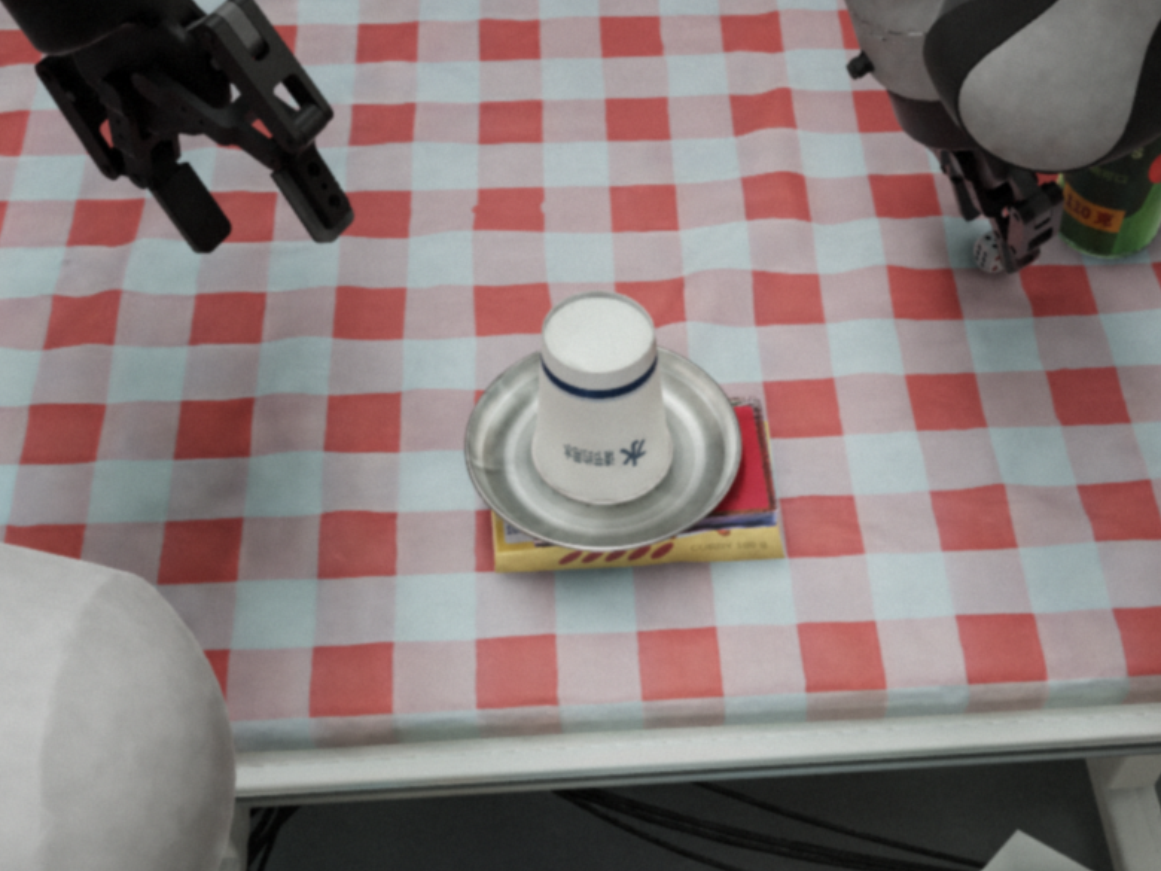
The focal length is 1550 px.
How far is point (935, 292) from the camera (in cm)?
90.5
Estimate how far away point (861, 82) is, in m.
1.004
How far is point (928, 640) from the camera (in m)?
0.779
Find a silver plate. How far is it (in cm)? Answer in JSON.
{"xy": [715, 447], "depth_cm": 79.3}
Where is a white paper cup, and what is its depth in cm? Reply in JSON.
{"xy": [613, 438], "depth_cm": 74.0}
